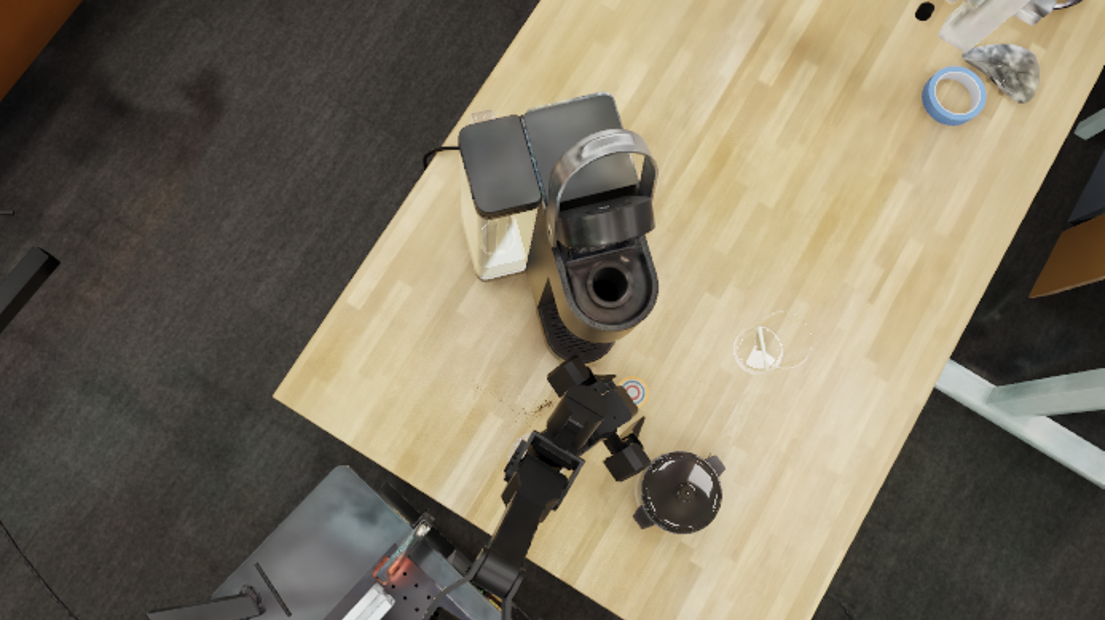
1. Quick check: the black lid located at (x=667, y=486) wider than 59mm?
yes
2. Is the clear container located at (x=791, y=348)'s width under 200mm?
yes
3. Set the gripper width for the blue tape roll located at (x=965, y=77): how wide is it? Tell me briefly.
Probably around 104mm.
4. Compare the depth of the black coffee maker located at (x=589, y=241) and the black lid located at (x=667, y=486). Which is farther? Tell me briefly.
The more distant is the black lid.
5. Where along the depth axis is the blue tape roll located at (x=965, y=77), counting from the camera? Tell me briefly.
I'd say 1183mm.
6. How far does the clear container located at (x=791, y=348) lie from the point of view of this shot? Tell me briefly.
Roughly 1092mm.
